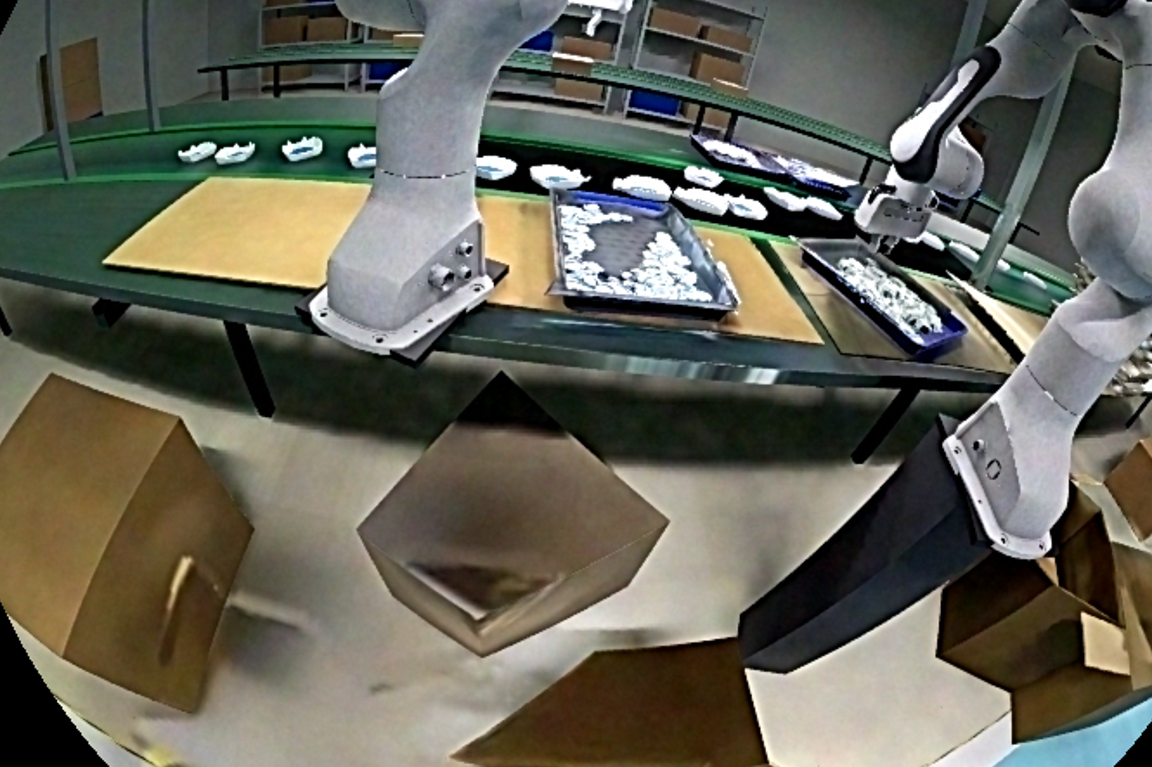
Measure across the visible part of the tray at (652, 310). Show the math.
Real size: about 20.3 cm
Edges: (563, 301), (724, 315)
Apparent size = sqrt((724 - 563)^2 + (315 - 301)^2) = 162 px
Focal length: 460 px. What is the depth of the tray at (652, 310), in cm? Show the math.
Distance from the camera = focal length * real size / apparent size = 460 * 20.3 / 162 = 57.6 cm
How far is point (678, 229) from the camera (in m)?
0.760
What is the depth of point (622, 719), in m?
0.468
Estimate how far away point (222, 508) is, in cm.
68.7
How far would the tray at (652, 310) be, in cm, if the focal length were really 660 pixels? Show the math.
Distance from the camera = focal length * real size / apparent size = 660 * 20.3 / 162 = 82.7 cm
